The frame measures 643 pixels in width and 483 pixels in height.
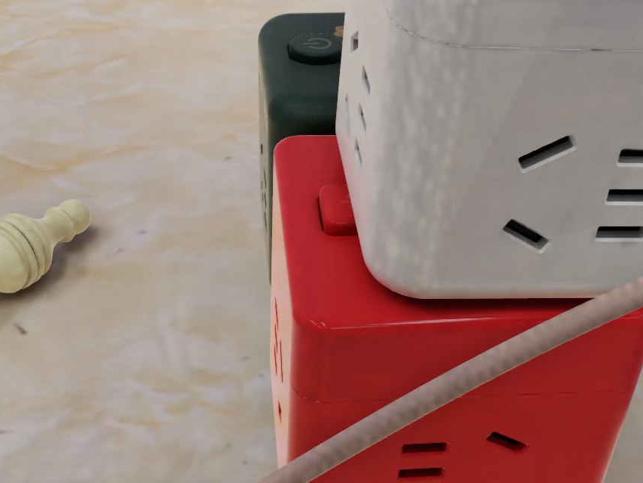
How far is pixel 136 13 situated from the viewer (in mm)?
460

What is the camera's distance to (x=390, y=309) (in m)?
0.14

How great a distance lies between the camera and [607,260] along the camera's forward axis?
135 mm

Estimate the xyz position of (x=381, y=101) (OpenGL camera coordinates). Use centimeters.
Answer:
(0.8, 1.9, -12.6)

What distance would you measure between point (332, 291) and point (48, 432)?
12.3cm

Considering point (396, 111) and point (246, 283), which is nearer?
point (396, 111)

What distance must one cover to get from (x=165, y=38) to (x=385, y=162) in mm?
331

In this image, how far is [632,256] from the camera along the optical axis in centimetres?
13.5

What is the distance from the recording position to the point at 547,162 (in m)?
0.12

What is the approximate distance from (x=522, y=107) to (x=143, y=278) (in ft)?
0.62

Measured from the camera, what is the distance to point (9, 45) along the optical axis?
0.42 m

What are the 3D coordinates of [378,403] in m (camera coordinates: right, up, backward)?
(0.009, -0.026, -0.147)

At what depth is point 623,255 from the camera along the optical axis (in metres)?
0.14

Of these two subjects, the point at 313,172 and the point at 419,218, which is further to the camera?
the point at 313,172

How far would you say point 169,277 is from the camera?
28.7cm

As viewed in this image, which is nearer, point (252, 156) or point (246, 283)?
point (246, 283)

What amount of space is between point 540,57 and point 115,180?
24.1 cm
